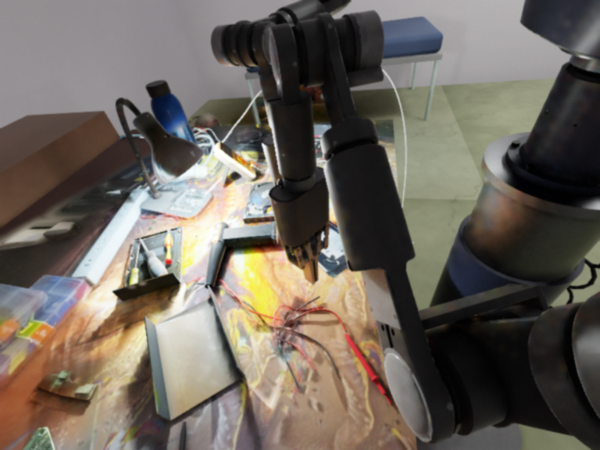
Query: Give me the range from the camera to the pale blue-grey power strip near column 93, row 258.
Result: The z-distance from the camera to the pale blue-grey power strip near column 93, row 258 is 61.8 centimetres.
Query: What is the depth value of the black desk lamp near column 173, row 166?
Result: The camera sees the black desk lamp near column 173, row 166 at a depth of 57.9 centimetres.
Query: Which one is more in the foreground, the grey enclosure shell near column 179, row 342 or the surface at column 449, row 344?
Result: Depth-wise, of the grey enclosure shell near column 179, row 342 and the surface at column 449, row 344, the nearer is the surface at column 449, row 344.
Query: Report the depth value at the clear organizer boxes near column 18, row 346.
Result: In camera coordinates, the clear organizer boxes near column 18, row 346 has a depth of 48.2 centimetres.
